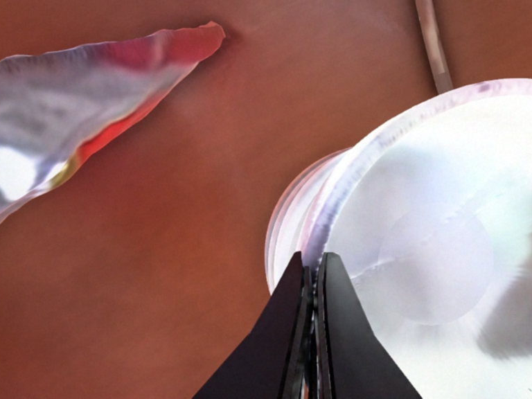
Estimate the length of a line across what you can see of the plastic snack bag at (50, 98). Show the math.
Real size ≈ 5.6 cm
Opposite edges: (13, 55), (96, 151)
Size in the image = √((96 − 13)² + (151 − 55)²) = 127 px
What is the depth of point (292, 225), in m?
0.161
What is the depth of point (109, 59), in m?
0.181
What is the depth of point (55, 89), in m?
0.163
